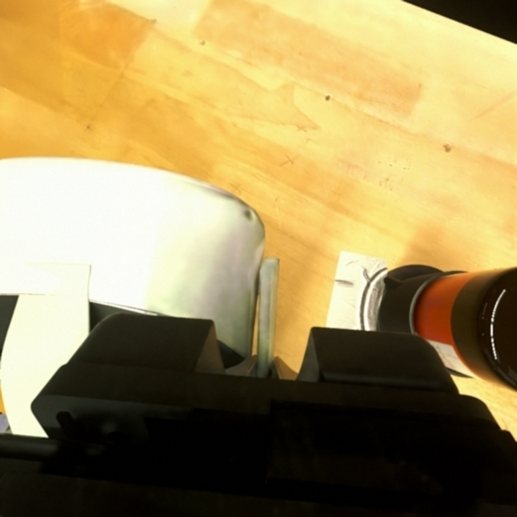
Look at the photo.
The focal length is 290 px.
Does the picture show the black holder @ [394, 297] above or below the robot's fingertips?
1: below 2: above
2
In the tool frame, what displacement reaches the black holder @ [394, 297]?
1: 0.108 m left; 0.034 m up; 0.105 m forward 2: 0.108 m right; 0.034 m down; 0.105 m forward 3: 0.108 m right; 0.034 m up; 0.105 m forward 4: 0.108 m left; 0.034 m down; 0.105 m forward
2
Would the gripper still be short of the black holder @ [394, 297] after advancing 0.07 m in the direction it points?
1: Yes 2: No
1
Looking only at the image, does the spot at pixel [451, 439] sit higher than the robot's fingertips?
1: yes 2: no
2
